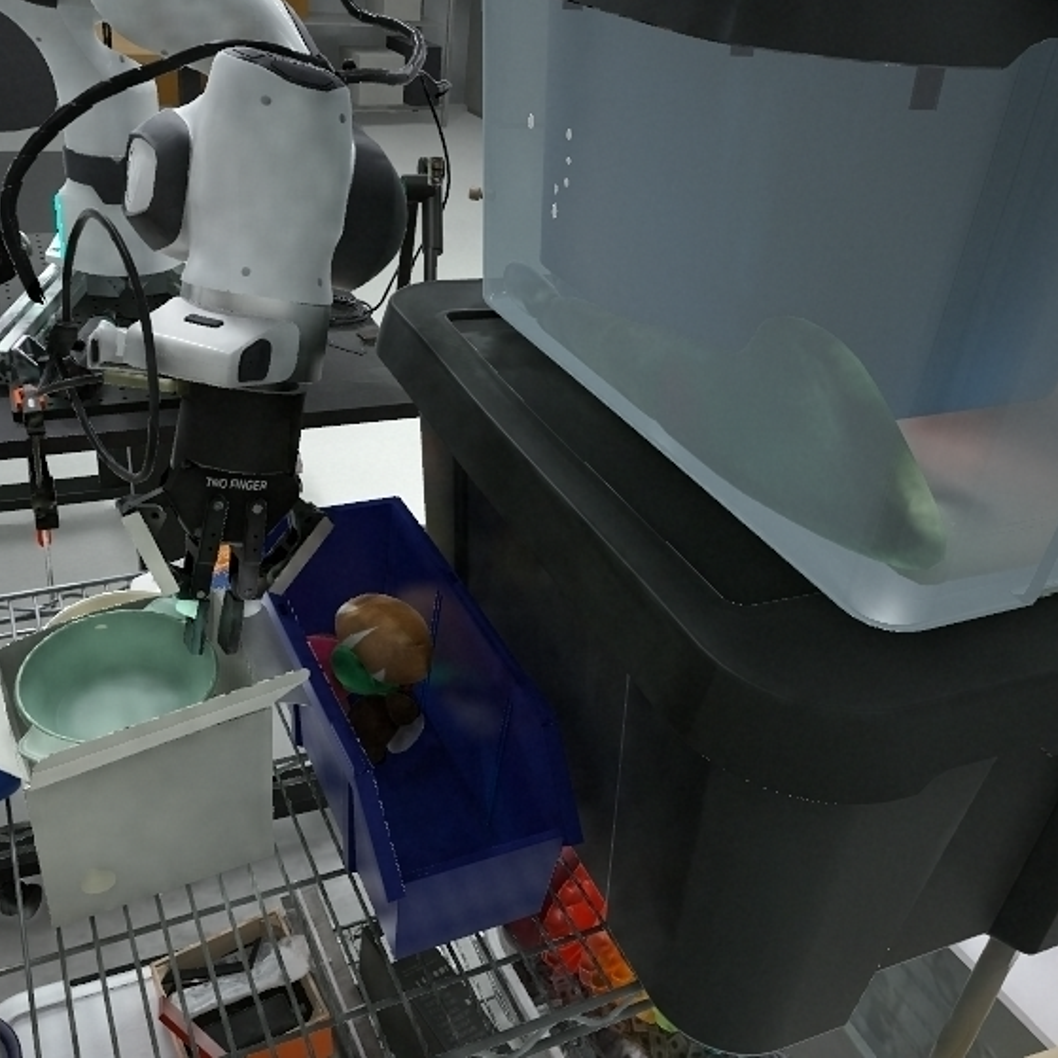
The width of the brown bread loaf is 2.2 inches.
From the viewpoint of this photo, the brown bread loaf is 30.4 inches away.
